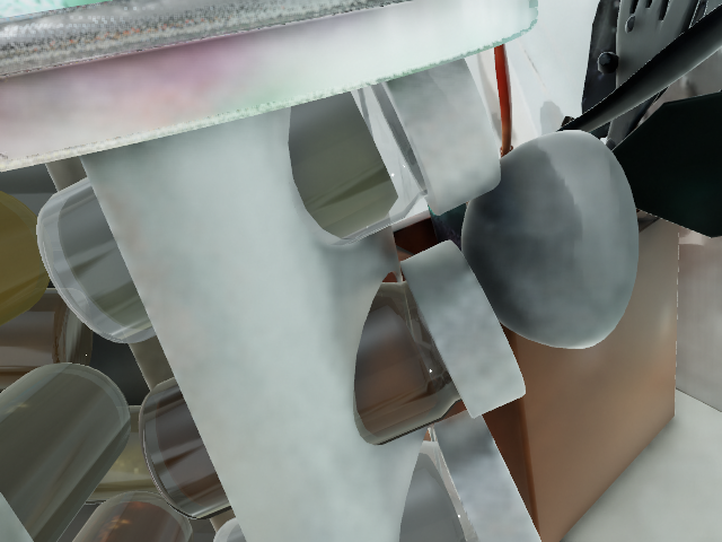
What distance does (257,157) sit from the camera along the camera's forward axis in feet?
0.35

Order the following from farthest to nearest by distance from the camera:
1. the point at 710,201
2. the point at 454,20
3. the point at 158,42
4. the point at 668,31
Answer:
the point at 710,201 > the point at 668,31 > the point at 454,20 > the point at 158,42

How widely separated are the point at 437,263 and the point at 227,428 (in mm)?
64

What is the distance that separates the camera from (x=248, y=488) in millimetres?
123

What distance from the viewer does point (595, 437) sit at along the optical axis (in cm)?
29.5

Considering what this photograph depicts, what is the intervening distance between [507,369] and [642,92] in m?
0.11

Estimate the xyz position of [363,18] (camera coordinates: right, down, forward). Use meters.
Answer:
(0.000, -0.034, 0.077)

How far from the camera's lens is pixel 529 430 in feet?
0.83

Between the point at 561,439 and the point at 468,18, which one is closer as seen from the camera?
the point at 468,18

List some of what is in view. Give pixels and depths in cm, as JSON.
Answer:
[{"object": "thin red rod", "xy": [500, 55], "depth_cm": 32.5}, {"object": "spice jar", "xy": [439, 322], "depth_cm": 13.5}, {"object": "black kitchen utensil", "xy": [653, 77], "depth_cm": 17.3}]

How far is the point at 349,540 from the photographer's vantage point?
147mm

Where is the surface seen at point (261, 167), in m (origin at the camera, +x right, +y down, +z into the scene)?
(-0.019, -0.020, 0.109)

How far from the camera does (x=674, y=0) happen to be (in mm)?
208

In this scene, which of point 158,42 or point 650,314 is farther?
point 650,314

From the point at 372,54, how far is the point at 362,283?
69 millimetres

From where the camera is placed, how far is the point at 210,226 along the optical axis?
104 mm

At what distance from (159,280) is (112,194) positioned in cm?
1.7

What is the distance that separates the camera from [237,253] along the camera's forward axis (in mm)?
109
